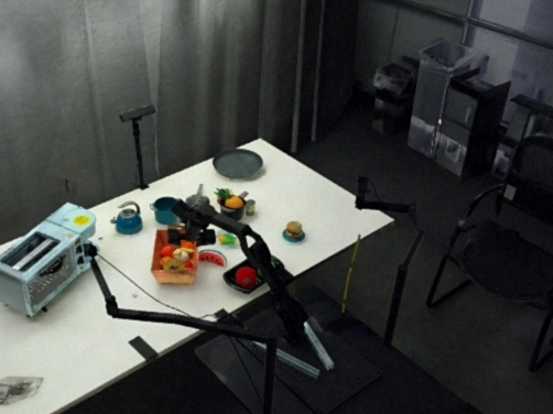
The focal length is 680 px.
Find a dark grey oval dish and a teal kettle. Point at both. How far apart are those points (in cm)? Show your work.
Dark grey oval dish: at (252, 163), depth: about 342.9 cm
Teal kettle: at (134, 228), depth: about 296.0 cm
Offset across the image: about 61.8 cm
Depth offset = 342.9 - 296.0 = 46.9 cm
Distance = sqrt(offset across the image^2 + depth offset^2) = sqrt(61.8^2 + 46.9^2) = 77.6 cm
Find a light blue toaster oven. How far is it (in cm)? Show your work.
Position in the image: (29, 271)
Edge pixels: (26, 233), (67, 284)
Size in pixels = sqrt((67 - 26)^2 + (284 - 233)^2) = 65 px
Actual size: about 25.0 cm
Depth = focal length * actual size / size in pixels = 680 * 25.0 / 65 = 261.5 cm
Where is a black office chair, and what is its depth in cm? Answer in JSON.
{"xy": [514, 261], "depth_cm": 331.6}
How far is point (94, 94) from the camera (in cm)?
344.3
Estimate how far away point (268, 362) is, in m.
2.094
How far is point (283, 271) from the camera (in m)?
2.785
